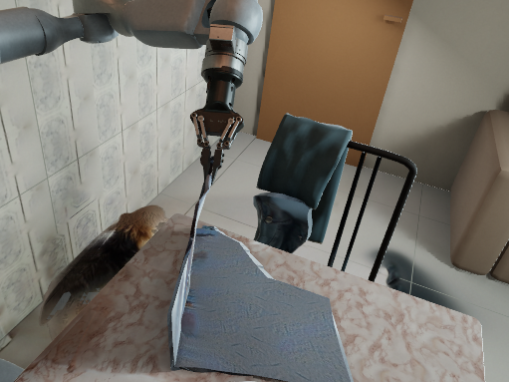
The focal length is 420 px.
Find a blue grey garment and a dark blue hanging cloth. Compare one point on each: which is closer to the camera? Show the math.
Blue grey garment: pixel (207, 306), depth ≈ 92.2 cm
Dark blue hanging cloth: pixel (315, 156), depth ≈ 125.2 cm
Comparison: 92.2 < 125.2
Closer to the camera: blue grey garment
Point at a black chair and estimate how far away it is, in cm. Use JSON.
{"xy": [387, 235], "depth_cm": 132.8}
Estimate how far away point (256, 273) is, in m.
1.020
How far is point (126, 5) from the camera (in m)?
0.854
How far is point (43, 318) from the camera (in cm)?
168.0
